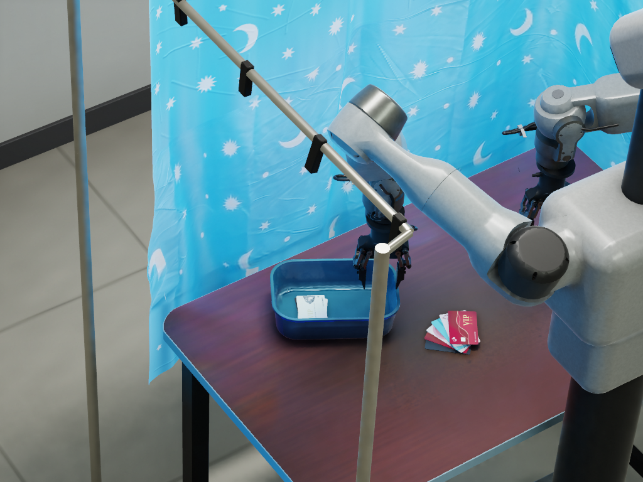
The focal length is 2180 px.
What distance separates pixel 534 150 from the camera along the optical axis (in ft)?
14.759

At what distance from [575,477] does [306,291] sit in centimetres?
64.3

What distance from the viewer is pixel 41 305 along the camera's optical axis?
202.68 inches

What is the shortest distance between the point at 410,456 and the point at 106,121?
196.7 cm

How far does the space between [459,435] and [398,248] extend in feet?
2.875

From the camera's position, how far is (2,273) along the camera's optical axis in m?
5.218

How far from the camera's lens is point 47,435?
4863 mm

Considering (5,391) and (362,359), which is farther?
(5,391)

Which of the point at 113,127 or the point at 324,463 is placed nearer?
the point at 324,463

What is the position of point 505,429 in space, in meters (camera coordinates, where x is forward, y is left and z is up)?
(3.950, -0.332, -0.341)

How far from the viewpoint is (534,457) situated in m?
4.875

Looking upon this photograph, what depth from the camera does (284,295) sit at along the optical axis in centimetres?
416.0

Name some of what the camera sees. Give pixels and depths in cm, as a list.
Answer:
- red vip card [460,324]: 411.4 cm

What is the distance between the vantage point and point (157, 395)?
16.275 ft

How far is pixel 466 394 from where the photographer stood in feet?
13.147

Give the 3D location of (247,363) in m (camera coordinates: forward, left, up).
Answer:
(4.041, 0.138, -0.226)

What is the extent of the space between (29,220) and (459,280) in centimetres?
150.6

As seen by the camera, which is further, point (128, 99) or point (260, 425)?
point (128, 99)
